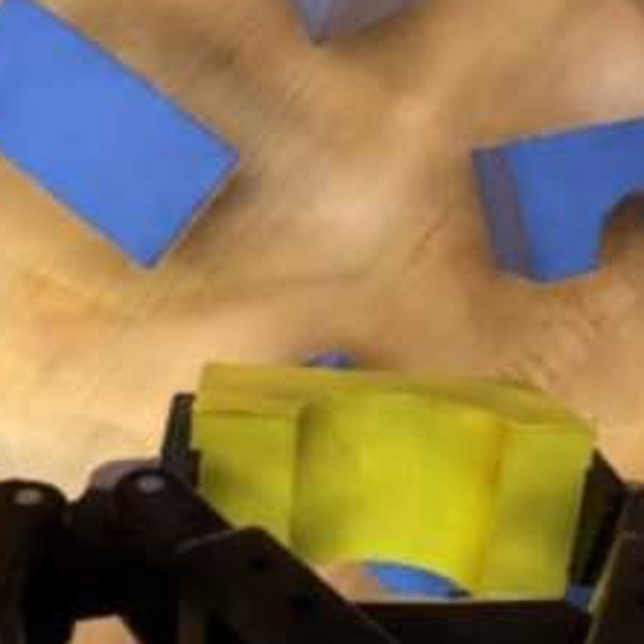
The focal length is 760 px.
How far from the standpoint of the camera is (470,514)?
0.146m

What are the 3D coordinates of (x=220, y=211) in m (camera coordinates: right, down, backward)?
(-0.030, -0.033, -0.222)

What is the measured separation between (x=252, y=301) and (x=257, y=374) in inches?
2.86

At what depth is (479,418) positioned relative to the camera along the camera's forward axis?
14.4cm

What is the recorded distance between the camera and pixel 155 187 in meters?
0.181

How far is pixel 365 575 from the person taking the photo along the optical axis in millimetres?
246

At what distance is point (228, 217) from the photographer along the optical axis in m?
0.222

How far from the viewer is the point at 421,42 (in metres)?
0.218

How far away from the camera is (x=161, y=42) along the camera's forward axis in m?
0.212

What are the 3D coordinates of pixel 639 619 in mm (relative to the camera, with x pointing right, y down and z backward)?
(40, 36, -84)

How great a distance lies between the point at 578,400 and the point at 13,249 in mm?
187

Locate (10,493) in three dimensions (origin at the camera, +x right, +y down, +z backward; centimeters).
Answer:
(-4.6, 2.5, -10.4)

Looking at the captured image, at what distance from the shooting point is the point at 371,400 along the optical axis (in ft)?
0.491

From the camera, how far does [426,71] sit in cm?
22.0

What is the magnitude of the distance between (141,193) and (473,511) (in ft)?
0.353

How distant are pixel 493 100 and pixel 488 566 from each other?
143 mm
